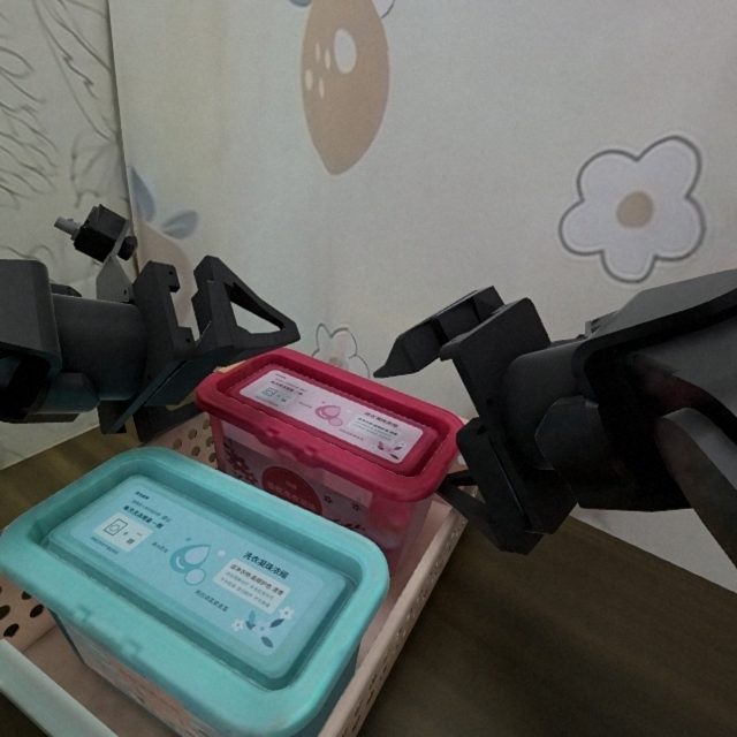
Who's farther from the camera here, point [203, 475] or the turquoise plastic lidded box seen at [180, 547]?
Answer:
Point [203, 475].
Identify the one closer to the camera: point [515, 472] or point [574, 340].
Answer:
Point [515, 472].
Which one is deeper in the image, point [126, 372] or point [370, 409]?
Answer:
Point [370, 409].
